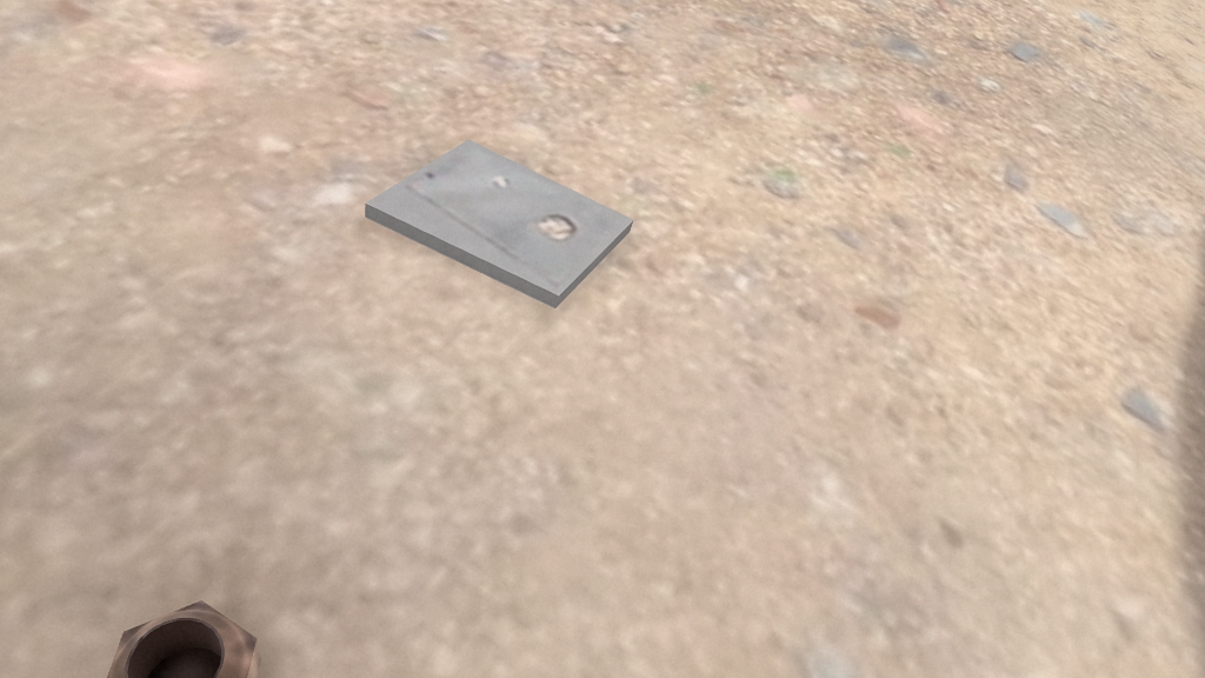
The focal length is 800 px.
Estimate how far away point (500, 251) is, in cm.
20.4
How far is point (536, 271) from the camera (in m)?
0.203
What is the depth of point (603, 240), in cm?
21.6
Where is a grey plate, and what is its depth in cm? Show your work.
Location: (486, 218)
Endpoints: (410, 175), (597, 266)
Span in pixels = √((597 - 410)² + (266 - 175)²) = 208 px
Real span ≈ 5.6 cm
Depth = focal length · real span / span in pixels = 800 · 5.6 / 208 = 21.5 cm
